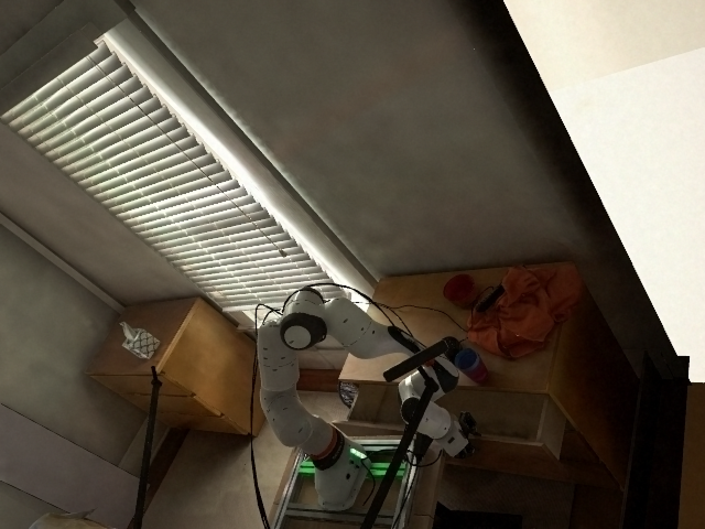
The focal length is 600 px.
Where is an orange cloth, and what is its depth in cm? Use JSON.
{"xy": [531, 321], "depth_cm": 184.3}
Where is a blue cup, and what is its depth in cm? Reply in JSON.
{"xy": [463, 364], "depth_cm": 188.1}
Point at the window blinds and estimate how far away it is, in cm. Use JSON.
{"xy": [63, 62], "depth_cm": 194.7}
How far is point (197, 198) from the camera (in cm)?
239.0
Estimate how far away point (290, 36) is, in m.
1.678
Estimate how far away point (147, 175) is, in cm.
238.5
